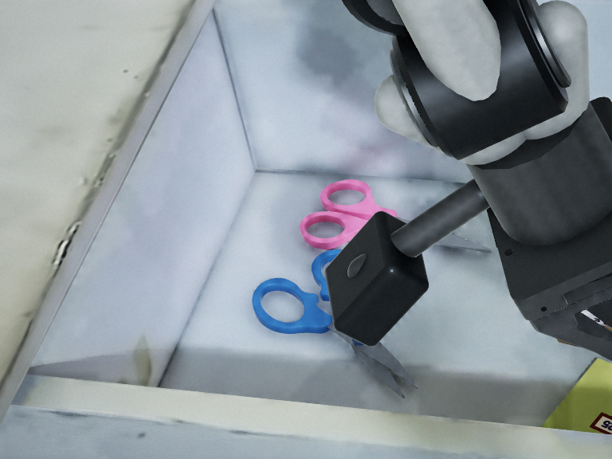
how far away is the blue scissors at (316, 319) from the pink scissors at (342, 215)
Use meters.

Approximately 0.09 m.

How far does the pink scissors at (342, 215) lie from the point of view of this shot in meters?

Approximately 1.34 m.

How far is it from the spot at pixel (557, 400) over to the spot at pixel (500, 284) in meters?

Approximately 0.10 m.

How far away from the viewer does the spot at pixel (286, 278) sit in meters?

Approximately 1.32 m.

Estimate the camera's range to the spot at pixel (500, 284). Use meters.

Approximately 1.28 m.

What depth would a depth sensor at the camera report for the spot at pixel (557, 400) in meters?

Approximately 1.21 m.

